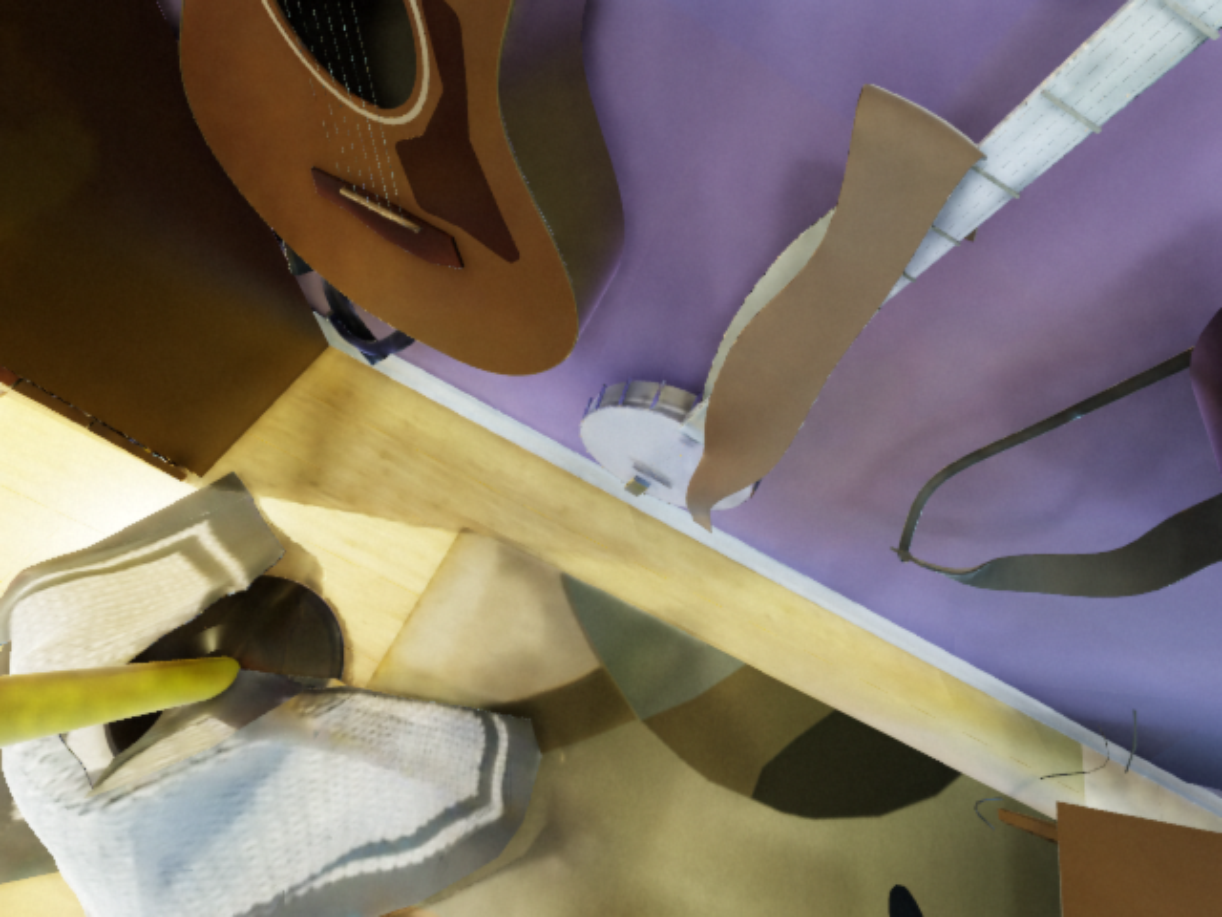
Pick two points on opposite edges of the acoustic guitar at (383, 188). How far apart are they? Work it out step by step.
Physical size: about 38.6 cm
Endpoints: (236, 188), (618, 188)
Apparent size = 618 - 236 = 382 px
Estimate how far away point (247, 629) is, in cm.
78.1
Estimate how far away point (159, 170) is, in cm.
55.8
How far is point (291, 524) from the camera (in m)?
0.902
